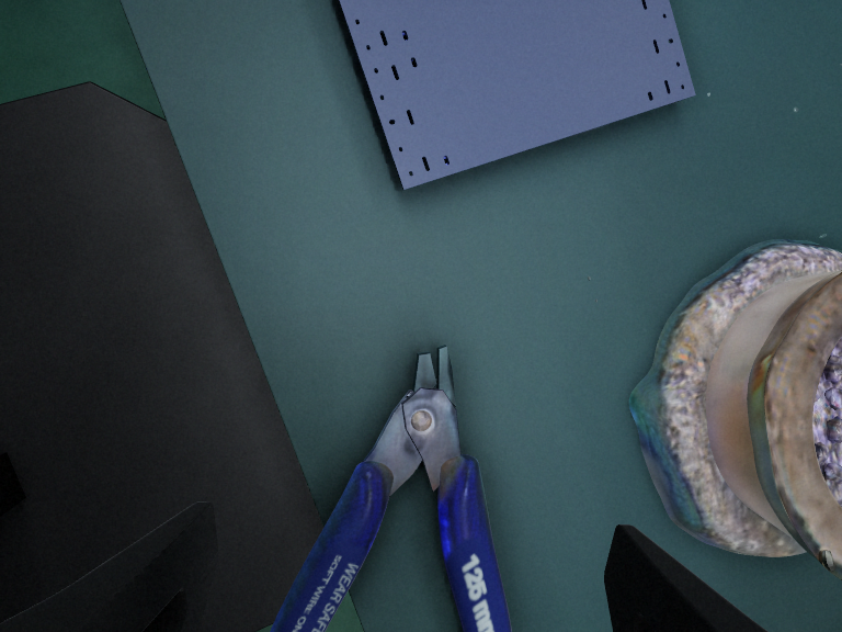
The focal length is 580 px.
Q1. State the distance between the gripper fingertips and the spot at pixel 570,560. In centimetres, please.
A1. roughly 11.1 cm

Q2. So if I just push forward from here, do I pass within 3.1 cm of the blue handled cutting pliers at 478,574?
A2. No.

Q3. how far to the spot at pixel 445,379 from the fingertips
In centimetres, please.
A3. The spot at pixel 445,379 is 7.1 cm away.

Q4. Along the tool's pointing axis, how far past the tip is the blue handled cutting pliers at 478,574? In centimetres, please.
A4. 4.7 cm more.

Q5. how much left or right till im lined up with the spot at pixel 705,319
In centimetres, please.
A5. 9.5 cm to the right, more or less.

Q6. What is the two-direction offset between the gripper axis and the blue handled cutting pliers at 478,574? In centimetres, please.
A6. Go 1.8 cm to the right and 6.1 cm down.

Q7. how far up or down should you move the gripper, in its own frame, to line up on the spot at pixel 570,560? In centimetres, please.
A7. For the arm to point straight at the spot at pixel 570,560, its up/down shift in the end effector's frame is 7.4 cm down.

